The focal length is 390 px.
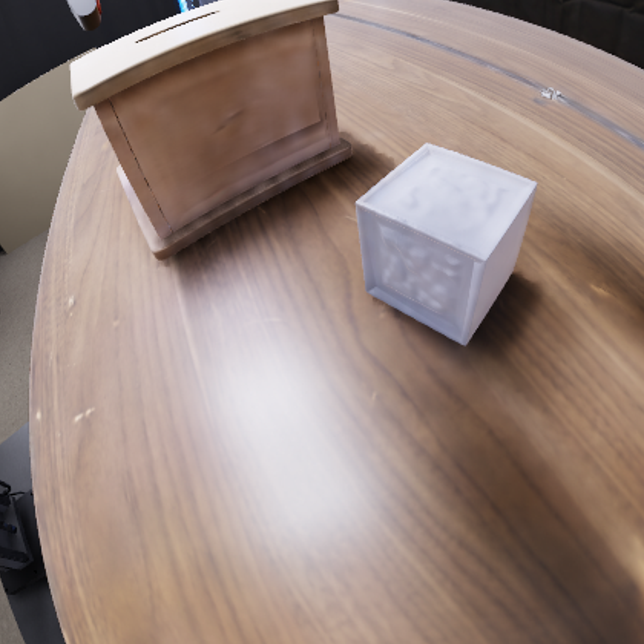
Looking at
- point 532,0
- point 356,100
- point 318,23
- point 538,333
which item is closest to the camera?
point 538,333

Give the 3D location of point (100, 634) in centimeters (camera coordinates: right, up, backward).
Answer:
(-9.3, -12.9, -10.7)

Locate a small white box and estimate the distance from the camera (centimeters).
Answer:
[433, 244], 12.9 centimeters

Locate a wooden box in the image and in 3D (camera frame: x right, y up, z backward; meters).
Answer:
[235, 143], at (-0.052, 0.100, -0.204)

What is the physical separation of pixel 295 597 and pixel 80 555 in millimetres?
96

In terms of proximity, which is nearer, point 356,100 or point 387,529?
point 387,529

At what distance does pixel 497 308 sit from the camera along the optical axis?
0.540 ft

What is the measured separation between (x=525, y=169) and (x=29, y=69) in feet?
7.351

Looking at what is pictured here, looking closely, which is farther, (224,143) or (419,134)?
(419,134)

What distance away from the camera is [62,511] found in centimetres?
13.9

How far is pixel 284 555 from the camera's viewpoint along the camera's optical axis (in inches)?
4.82

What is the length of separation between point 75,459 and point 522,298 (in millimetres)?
224

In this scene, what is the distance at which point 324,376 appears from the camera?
16.1cm

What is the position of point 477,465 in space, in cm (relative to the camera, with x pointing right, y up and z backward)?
(5.5, -5.4, -12.9)

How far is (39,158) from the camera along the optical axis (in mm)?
1619

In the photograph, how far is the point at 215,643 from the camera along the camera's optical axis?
0.345 ft

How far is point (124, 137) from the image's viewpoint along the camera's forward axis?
0.163 meters

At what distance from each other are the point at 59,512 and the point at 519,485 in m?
0.195

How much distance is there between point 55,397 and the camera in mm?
175
